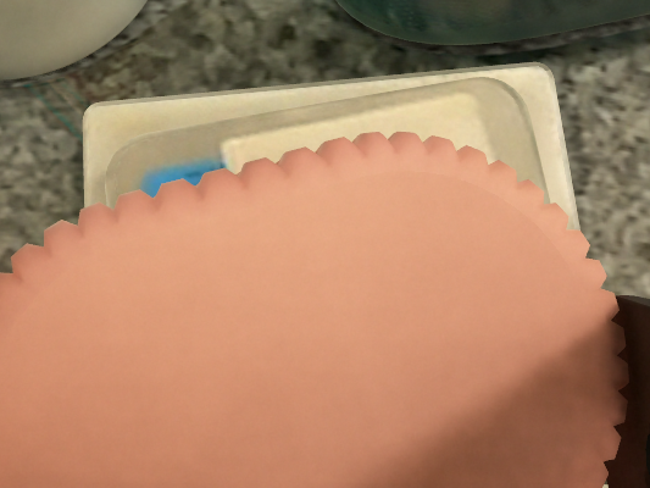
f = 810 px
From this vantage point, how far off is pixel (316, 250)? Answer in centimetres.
7.1 centimetres.

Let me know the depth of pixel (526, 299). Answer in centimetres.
7.3 centimetres.

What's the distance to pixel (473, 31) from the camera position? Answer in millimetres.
177 millimetres.

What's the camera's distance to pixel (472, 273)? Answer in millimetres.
73 millimetres.

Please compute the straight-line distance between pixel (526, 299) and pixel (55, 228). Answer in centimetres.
4.2 centimetres.

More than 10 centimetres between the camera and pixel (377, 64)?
Yes.

